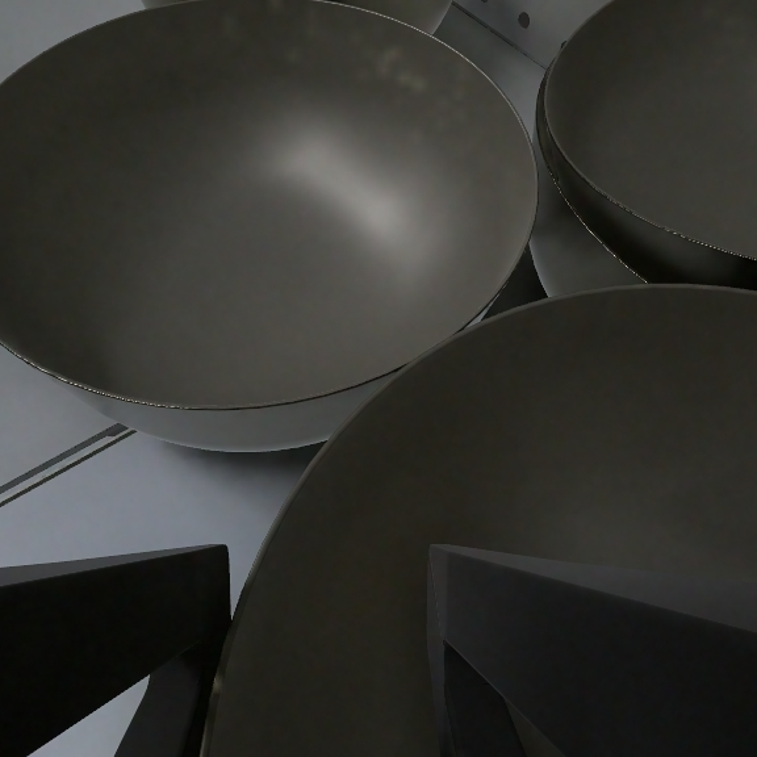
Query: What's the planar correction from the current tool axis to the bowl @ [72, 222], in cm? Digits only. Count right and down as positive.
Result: -7.0, -5.8
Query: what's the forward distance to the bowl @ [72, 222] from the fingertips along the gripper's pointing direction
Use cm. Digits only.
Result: 8.4
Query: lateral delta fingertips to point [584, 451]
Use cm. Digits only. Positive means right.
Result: 5.0
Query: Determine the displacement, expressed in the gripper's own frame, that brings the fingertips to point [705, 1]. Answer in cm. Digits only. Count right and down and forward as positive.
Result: 9.8, -11.7, 9.8
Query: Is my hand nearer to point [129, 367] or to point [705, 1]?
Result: point [129, 367]
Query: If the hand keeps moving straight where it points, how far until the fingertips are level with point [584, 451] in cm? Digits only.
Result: 4.0
